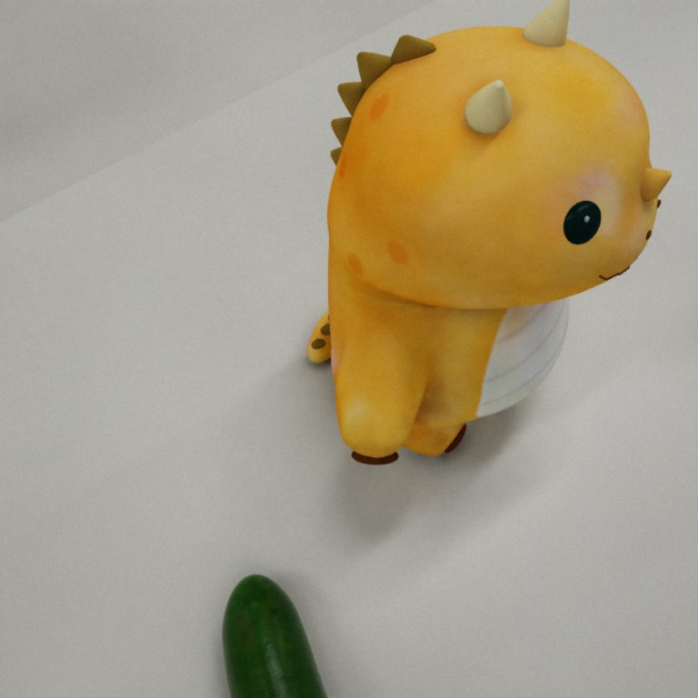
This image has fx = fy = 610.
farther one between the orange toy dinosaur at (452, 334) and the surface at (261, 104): The surface at (261, 104)
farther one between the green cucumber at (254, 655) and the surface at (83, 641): The surface at (83, 641)
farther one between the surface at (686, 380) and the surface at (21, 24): The surface at (21, 24)
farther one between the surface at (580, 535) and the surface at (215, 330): The surface at (215, 330)
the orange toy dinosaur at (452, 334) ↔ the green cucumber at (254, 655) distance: 17.8 centimetres
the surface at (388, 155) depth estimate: 22.3 centimetres
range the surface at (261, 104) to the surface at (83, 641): 41.9 centimetres
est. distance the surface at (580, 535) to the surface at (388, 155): 24.9 centimetres
